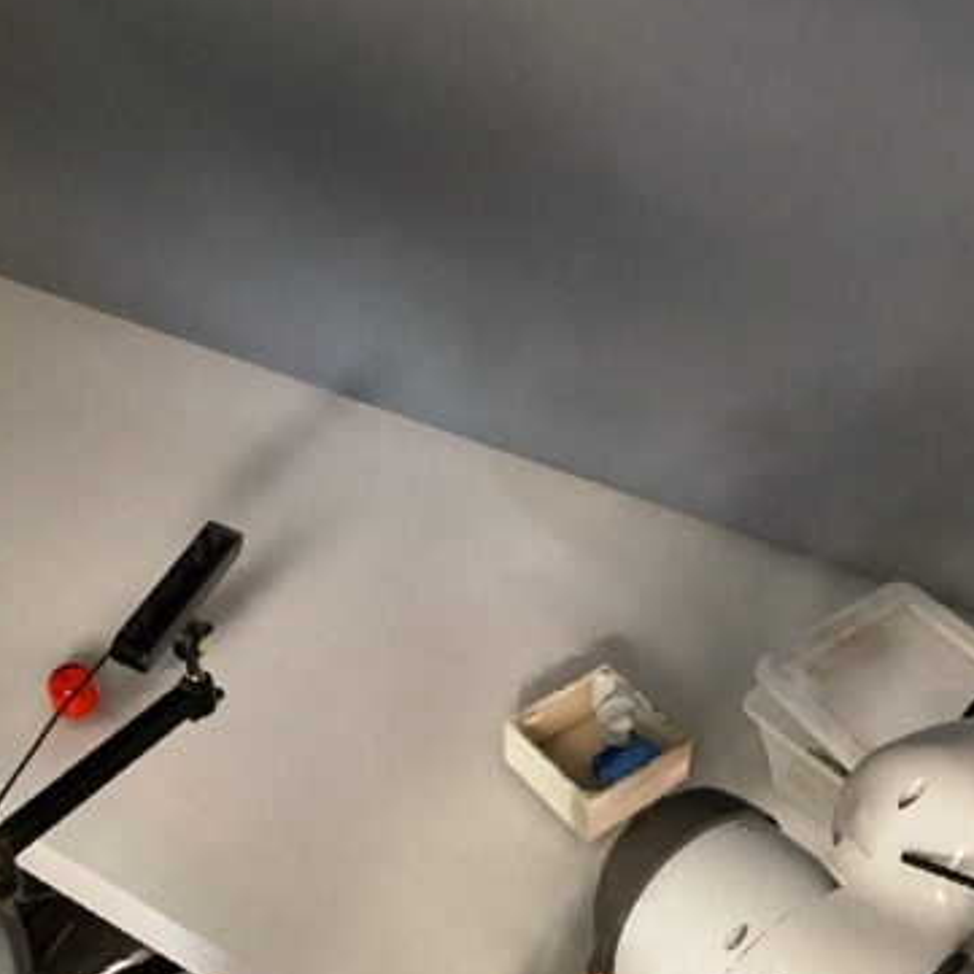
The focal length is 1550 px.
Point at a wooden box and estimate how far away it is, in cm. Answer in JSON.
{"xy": [551, 756], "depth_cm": 158.4}
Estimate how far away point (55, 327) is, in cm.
234.0
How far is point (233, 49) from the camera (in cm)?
185.4
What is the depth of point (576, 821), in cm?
150.7
